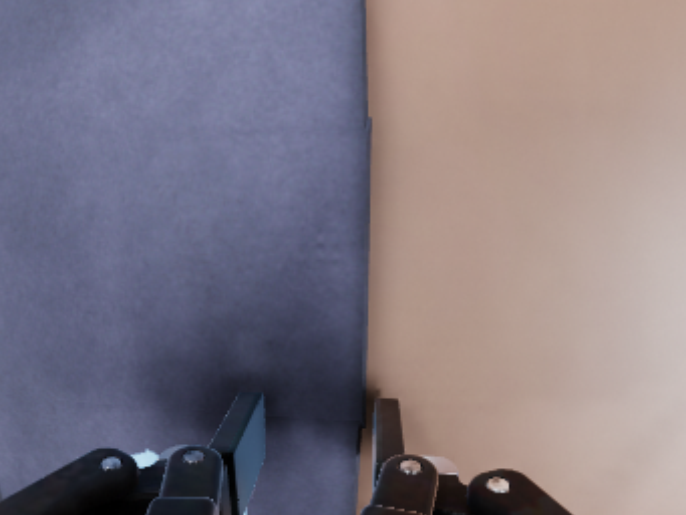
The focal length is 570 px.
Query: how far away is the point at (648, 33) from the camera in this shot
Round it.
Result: about 14 cm
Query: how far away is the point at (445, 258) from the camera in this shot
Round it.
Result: about 16 cm
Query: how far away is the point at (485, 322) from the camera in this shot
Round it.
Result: about 16 cm
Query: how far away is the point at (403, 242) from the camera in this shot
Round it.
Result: about 16 cm
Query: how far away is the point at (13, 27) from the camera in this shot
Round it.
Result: about 15 cm
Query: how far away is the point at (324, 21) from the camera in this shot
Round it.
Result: about 14 cm
